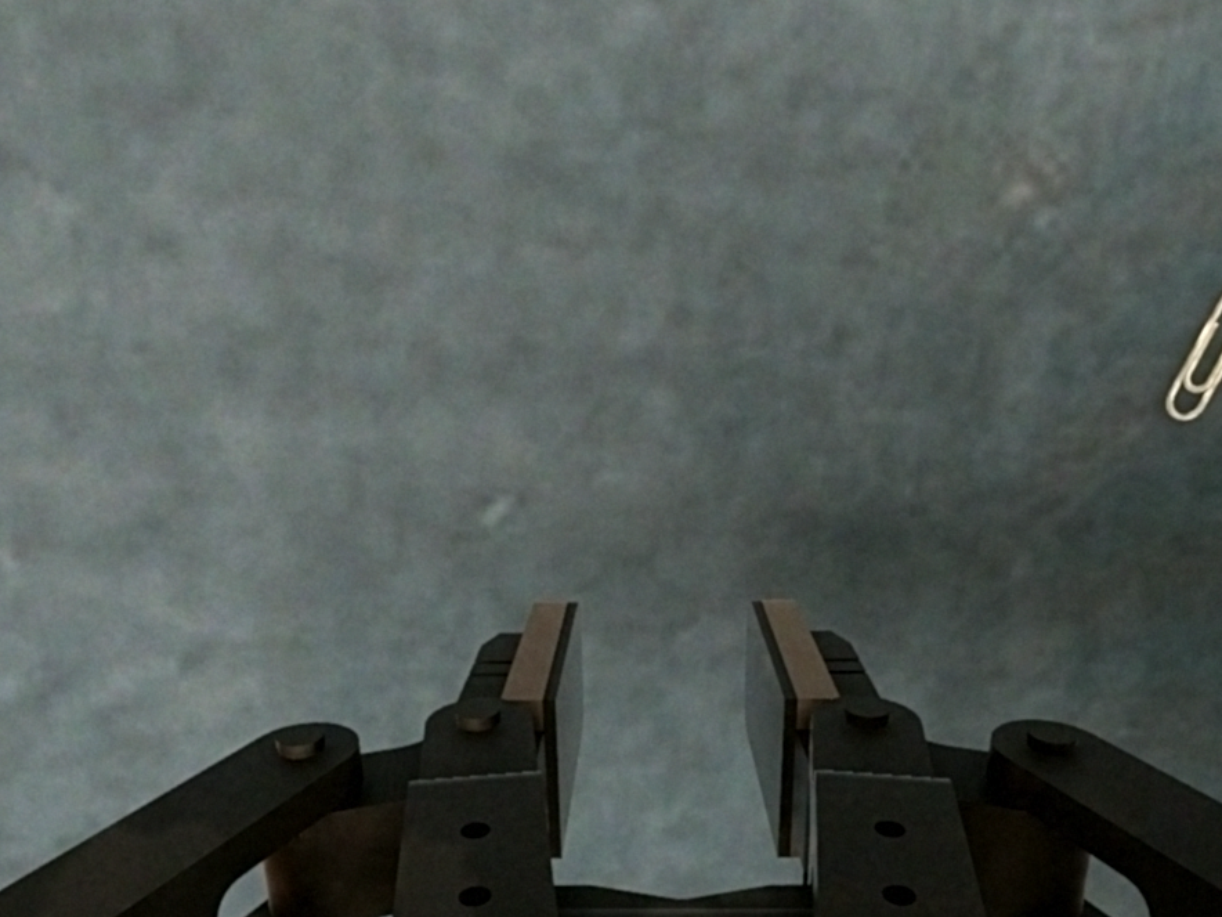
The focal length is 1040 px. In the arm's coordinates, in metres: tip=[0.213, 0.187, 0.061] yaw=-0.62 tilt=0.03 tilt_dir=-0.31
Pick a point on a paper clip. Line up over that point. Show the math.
Paper clip: at (1195, 354)
Where the gripper would land: (647, 540)
Error right in the picture ≈ 0.111 m
Error up in the picture ≈ 0.037 m
Picture right, in the arm's axes = (cos(yaw), sin(yaw)) = (cos(-0.62), sin(-0.62)) = (0.814, -0.581)
Picture up, in the arm's axes = (-sin(yaw), cos(yaw)) = (0.581, 0.814)
Move = error right × picture right + error up × picture up = 0.111 × (0.814, -0.581) + 0.037 × (0.581, 0.814) = (0.112, -0.034) m
Goal = tip + move = (0.213, 0.187) + (0.112, -0.034) = (0.325, 0.153) m
Length of the move = √(0.112² + (-0.034)²) = 0.117 m
Lined up to begin with (within 0.02 m)? 0.117 ≥ 0.02, so no
